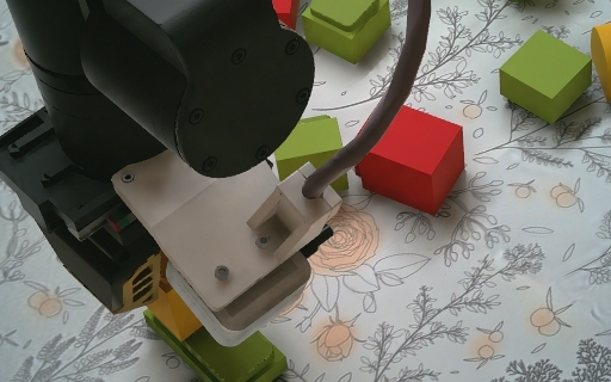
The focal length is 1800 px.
Of pixel (466, 379) and pixel (312, 198), the more distant from the viewpoint is pixel (466, 379).
Between pixel (102, 1) and pixel (387, 245), the lens is nearest to pixel (102, 1).
Of pixel (292, 82) and pixel (572, 99), the camera is closer to pixel (292, 82).
The distance separating pixel (572, 99) and pixel (292, 82) is roughly 29 cm.
Pixel (568, 203) has a depth from the camera of 84 cm.
A string stretched from pixel (466, 379) to pixel (312, 198) would measure 17 cm.
